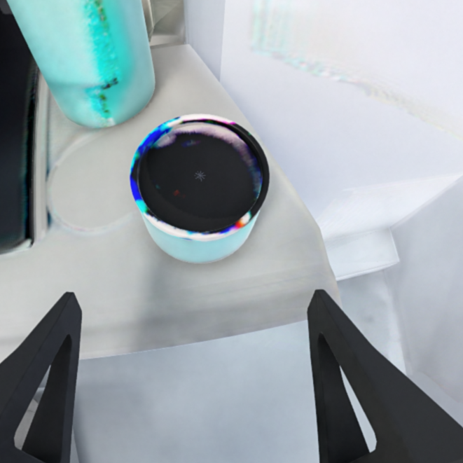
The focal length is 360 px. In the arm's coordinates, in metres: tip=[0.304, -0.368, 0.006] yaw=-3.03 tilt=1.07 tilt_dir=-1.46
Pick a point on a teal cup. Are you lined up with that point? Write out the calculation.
Teal cup: pixel (227, 181)
Going straight down, the gripper lands at: (194, 315)
Offset right in the image ≈ 0.015 m
Offset up in the image ≈ 0.057 m
Image right, in the arm's axes = (cos(yaw), sin(yaw)) = (cos(-3.03), sin(-3.03)) = (-0.994, -0.111)
Image up, in the arm's axes = (-sin(yaw), cos(yaw)) = (0.111, -0.994)
Move = offset right × image right + offset up × image up = 0.015 × (-0.994, -0.111) + 0.057 × (0.111, -0.994) = (-0.009, -0.058) m
Goal = tip + move = (0.304, -0.368) + (-0.009, -0.058) = (0.295, -0.426) m
Length of the move = √((-0.009)² + (-0.058)²) = 0.059 m
Lined up (within 0.02 m)? 0.059 ≥ 0.02, so no
